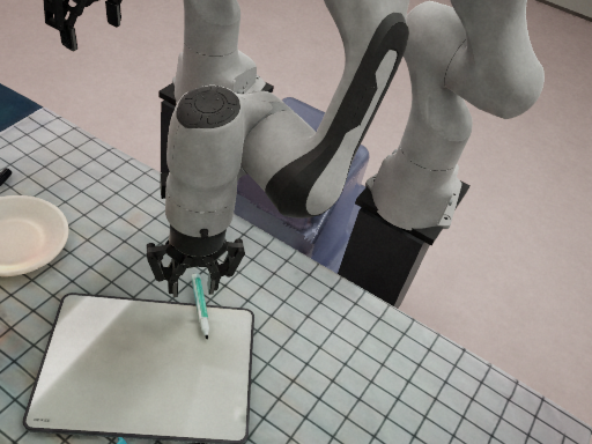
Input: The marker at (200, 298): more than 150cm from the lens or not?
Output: no
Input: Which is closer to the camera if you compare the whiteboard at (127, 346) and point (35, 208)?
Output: Of point (35, 208) and the whiteboard at (127, 346), the one nearer the lens is the whiteboard at (127, 346).
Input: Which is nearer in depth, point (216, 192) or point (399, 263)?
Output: Of point (216, 192) and point (399, 263), the camera is closer to point (216, 192).
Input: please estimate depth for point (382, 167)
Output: Looking through the camera, point (382, 167) is about 118cm away.
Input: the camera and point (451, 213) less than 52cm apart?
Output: no
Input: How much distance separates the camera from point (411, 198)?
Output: In this image, the depth of point (411, 198) is roughly 113cm.
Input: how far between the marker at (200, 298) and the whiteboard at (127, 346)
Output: Going straight from the marker at (200, 298) to the whiteboard at (127, 346) covers 13cm.
